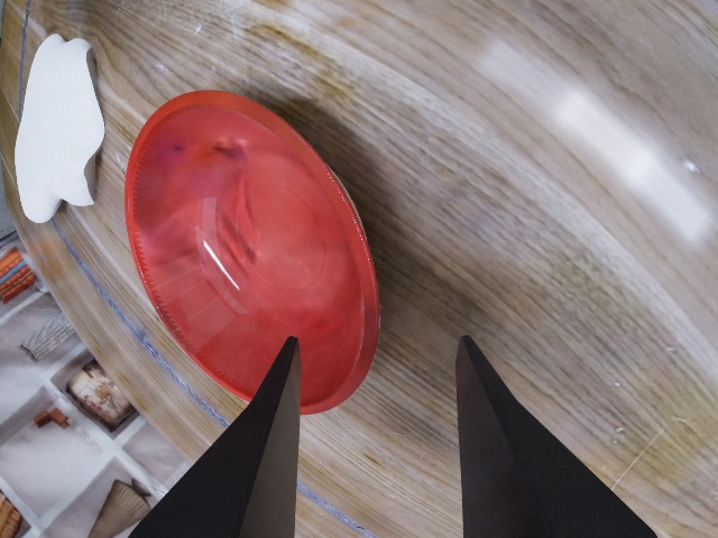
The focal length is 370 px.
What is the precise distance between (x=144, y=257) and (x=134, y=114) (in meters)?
0.119

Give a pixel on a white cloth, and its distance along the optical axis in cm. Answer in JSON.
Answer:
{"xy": [44, 167], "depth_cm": 27.7}

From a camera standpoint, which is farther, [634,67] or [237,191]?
[237,191]

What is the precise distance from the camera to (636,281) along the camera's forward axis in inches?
4.89

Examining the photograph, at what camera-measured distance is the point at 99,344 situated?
489 mm

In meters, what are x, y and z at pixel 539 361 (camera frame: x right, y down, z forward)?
(0.087, 0.045, 0.160)

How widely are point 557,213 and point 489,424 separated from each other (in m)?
0.094

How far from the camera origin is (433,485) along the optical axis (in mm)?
236

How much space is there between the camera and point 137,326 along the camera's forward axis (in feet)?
1.191

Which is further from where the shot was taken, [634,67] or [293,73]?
[293,73]

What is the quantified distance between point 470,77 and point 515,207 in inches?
2.17

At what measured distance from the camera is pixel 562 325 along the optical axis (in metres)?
0.148

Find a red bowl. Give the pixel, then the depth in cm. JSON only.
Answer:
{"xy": [199, 177], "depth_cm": 19.6}

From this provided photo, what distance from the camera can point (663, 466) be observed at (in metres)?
0.143

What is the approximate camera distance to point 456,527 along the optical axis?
24.9cm

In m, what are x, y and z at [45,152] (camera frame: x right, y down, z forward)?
(-0.320, -0.118, 0.268)

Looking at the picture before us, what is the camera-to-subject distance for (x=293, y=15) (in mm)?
145

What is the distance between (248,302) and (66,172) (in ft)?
0.753

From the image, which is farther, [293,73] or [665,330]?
[293,73]
